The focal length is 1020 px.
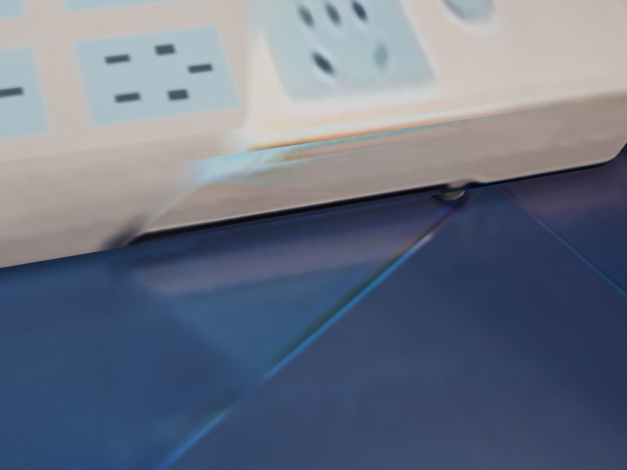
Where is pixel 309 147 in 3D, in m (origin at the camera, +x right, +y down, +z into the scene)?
(-0.001, -0.018, 0.208)

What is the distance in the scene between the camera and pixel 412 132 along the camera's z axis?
215mm

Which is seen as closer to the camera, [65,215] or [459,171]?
[65,215]

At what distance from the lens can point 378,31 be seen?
8.77 inches

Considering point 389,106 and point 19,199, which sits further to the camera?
point 389,106

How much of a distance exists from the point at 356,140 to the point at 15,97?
0.225 ft

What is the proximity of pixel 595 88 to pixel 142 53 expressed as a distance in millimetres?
99

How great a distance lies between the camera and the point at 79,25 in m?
0.210

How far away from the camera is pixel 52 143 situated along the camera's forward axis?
0.194m

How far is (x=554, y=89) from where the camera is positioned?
0.223m

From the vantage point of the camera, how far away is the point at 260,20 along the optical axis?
219 millimetres

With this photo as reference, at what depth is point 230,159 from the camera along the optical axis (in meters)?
0.203

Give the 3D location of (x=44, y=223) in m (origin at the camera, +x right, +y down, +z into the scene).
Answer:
(-0.053, -0.002, 0.201)

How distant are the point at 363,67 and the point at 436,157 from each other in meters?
0.026

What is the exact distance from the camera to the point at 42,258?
0.212 metres

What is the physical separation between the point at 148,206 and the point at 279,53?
0.140ft

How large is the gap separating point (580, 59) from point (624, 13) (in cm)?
2.1

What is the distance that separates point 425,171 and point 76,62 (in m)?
0.079

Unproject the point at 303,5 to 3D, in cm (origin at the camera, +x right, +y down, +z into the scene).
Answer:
(-0.2, -5.0, 22.3)

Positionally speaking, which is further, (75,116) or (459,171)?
(459,171)

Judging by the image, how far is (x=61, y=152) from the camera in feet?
0.636
